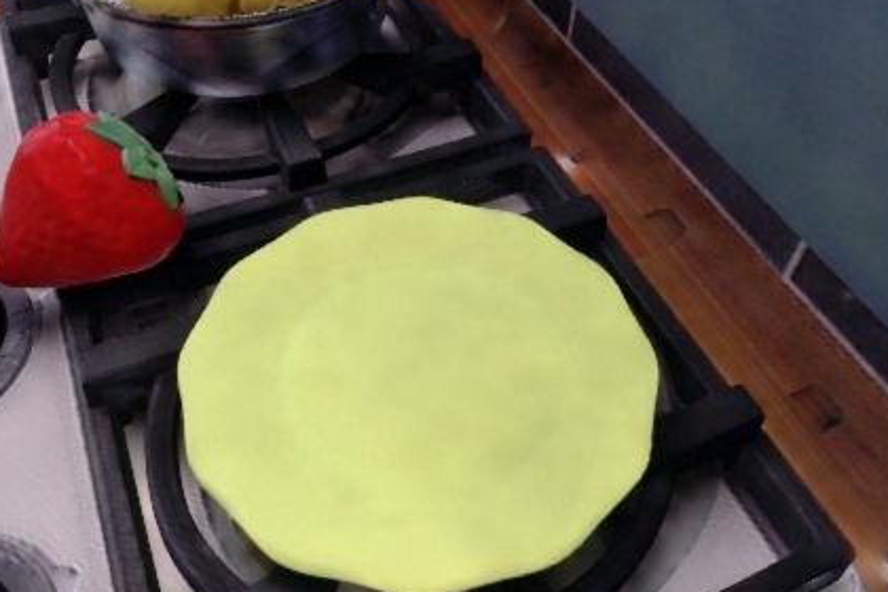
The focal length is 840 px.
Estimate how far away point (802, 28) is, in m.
0.162
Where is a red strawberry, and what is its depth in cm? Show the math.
Position in the image: (121, 218)
Opposite edges: (80, 112), (90, 283)
Apparent span = √((90 − 80)² + (283 − 112)²) = 171 px
True span ≈ 3.8 cm
Distance from the camera = focal length × true span ÷ apparent span = 840 × 3.8 ÷ 171 = 18.7 cm
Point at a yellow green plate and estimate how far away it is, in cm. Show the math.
Position in the image: (432, 392)
Opposite edges: (186, 437), (657, 359)
Apparent span = √((657 − 186)² + (437 − 359)²) = 477 px
True span ≈ 9.5 cm
Distance from the camera = focal length × true span ÷ apparent span = 840 × 9.5 ÷ 477 = 16.7 cm
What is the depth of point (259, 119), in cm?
25.1
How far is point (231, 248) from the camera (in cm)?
21.2
